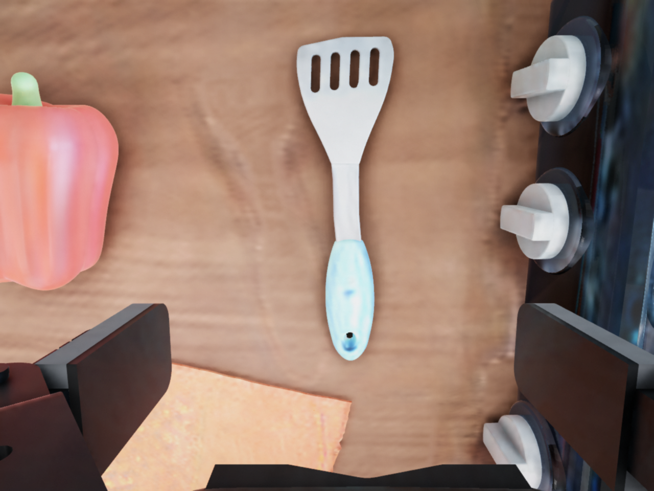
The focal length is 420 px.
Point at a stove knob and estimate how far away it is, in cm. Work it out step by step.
Position in the image: (545, 86)
Edges: (527, 106), (584, 49)
Size in pixels = sqrt((584 - 527)^2 + (106 - 49)^2) = 81 px
Actual size ≈ 2.7 cm
Depth = focal length * actual size / size in pixels = 420 * 2.7 / 81 = 14.0 cm
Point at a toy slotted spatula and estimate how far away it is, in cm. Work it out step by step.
Position in the image: (345, 280)
Edges: (345, 37), (345, 358)
Size in pixels = 358 - 37 = 321 px
Actual size ≈ 12.6 cm
Depth = focal length * actual size / size in pixels = 420 * 12.6 / 321 = 16.5 cm
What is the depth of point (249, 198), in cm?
16.8
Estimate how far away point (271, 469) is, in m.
0.04
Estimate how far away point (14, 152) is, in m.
0.12
